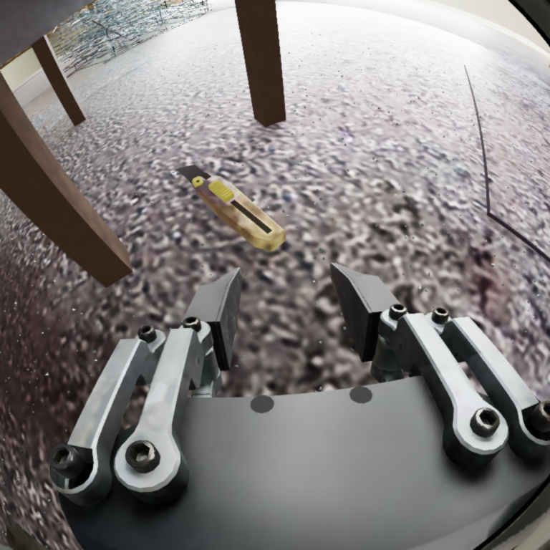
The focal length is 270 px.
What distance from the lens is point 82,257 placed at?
0.527 ft

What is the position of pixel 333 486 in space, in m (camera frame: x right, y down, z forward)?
(0.009, 0.031, 0.032)

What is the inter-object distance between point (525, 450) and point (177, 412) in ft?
0.200

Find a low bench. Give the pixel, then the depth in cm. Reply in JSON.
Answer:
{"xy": [36, 166], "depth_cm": 9.8}

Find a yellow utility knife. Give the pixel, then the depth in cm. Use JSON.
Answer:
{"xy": [268, 229], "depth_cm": 19.1}

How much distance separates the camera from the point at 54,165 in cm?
11.8

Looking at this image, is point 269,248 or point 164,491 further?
point 269,248

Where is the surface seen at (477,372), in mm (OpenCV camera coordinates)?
(44, 21, 45)

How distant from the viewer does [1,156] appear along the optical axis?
7.9 centimetres

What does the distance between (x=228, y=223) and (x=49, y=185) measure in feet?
0.434

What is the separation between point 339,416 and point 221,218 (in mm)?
189

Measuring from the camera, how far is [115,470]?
0.028 metres

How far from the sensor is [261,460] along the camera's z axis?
3.7 cm

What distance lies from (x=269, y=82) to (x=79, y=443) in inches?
12.06

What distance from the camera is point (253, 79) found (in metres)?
0.234

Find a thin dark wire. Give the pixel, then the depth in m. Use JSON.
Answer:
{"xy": [508, 226], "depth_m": 0.186}

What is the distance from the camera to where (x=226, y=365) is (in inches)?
3.43

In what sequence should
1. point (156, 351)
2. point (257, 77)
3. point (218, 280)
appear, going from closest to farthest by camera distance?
point (156, 351) < point (218, 280) < point (257, 77)

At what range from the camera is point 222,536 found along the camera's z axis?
0.025 meters
